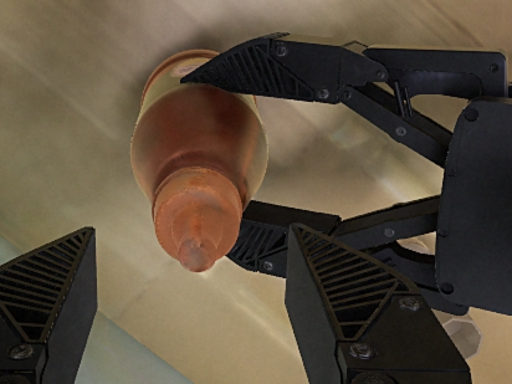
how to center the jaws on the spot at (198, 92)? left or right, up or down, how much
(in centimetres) right: 0.3 / up: 3.5
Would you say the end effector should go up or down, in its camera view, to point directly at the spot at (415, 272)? down
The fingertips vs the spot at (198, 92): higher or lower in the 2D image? lower
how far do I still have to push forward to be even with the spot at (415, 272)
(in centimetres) 7.1
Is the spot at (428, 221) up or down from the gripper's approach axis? down
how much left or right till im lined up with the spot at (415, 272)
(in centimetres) right: 9.5
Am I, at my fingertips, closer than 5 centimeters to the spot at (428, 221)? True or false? false
